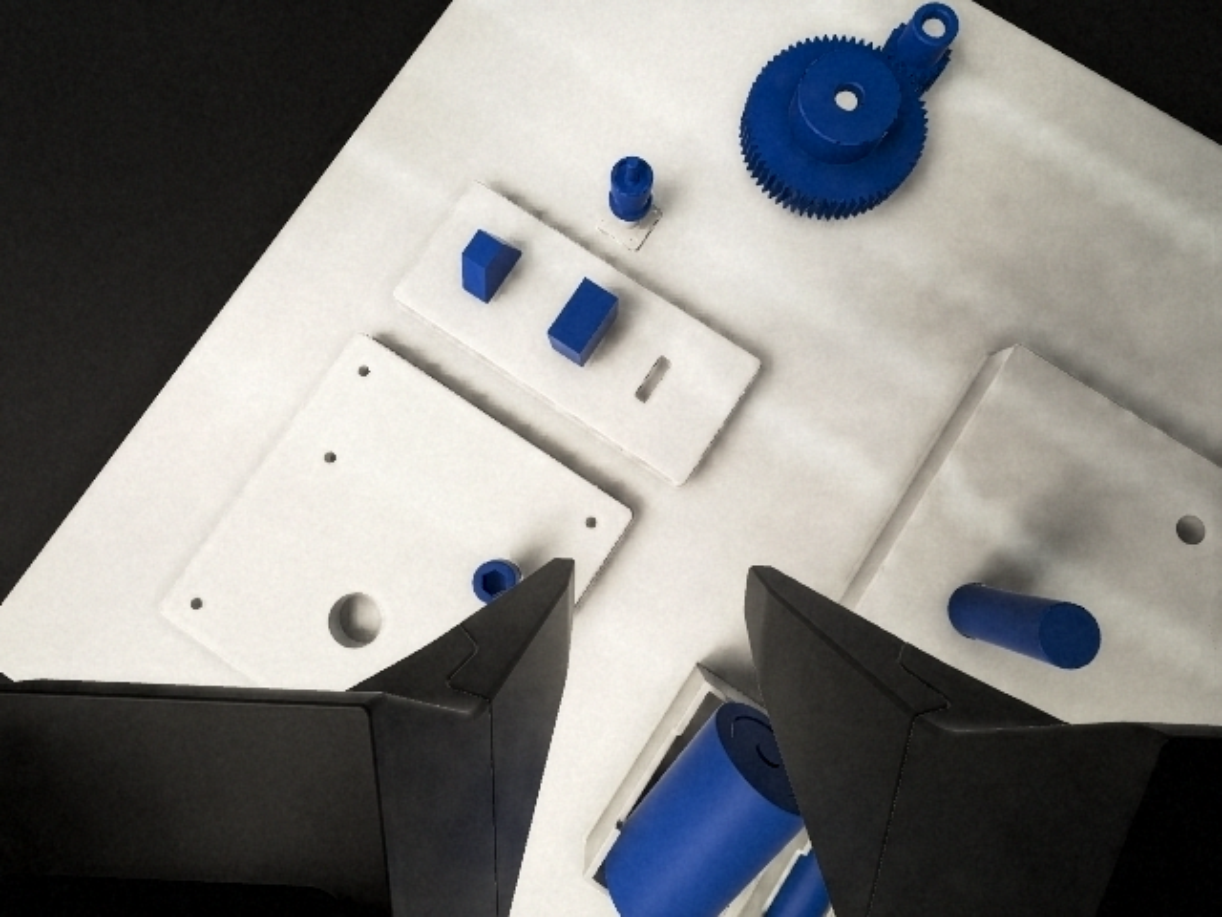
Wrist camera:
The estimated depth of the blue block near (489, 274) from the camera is 18 centimetres.
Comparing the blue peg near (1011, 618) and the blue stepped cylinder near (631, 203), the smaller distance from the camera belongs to the blue peg.
